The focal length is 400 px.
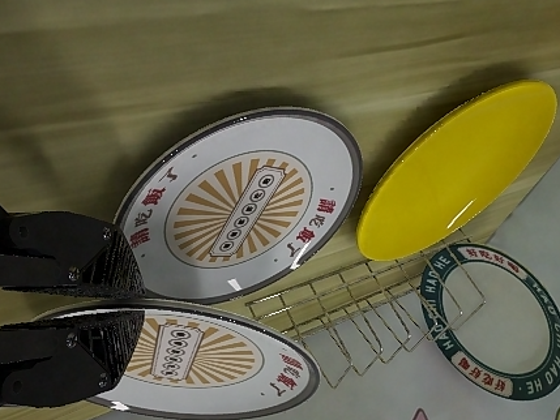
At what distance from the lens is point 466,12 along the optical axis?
0.256m

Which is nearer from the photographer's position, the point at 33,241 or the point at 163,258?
the point at 33,241

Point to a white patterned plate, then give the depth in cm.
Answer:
(231, 215), 27.8 cm

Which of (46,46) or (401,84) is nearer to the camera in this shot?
(46,46)

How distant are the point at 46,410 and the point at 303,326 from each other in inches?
11.79

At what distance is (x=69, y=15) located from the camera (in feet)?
0.532

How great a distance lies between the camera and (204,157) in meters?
0.228

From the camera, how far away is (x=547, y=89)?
31.5 centimetres

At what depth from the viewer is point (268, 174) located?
0.266m

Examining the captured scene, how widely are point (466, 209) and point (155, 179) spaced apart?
34.7cm

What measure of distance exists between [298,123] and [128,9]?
0.327 ft

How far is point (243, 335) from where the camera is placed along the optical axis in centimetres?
22.1

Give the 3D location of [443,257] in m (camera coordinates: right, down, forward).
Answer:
(0.211, 0.069, 0.504)

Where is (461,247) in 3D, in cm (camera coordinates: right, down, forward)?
(21.8, 5.2, 47.0)

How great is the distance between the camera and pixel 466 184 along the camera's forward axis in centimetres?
41.0

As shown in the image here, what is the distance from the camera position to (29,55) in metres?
0.164

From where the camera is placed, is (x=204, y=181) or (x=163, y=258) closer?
(x=204, y=181)

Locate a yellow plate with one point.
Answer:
[462,168]

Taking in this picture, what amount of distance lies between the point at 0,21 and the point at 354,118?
7.54 inches
